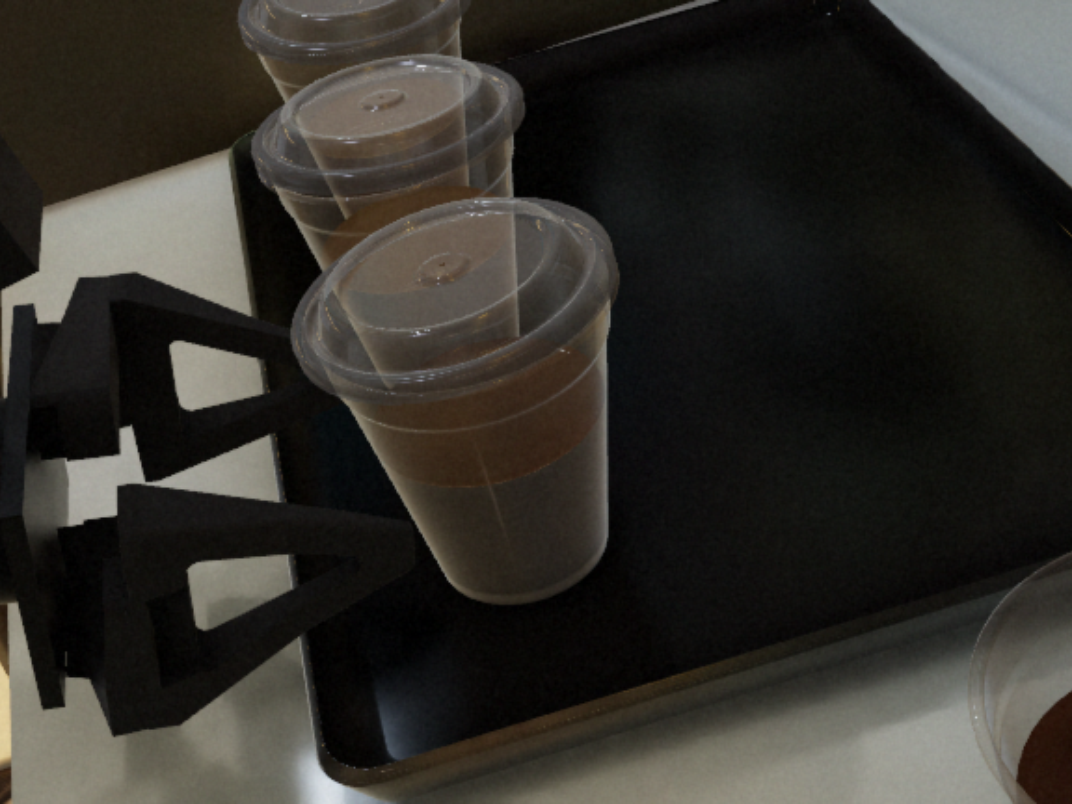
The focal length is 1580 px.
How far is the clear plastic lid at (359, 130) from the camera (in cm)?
53.0
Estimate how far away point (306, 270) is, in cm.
66.5
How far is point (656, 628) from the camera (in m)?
0.465
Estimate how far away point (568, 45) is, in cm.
75.4
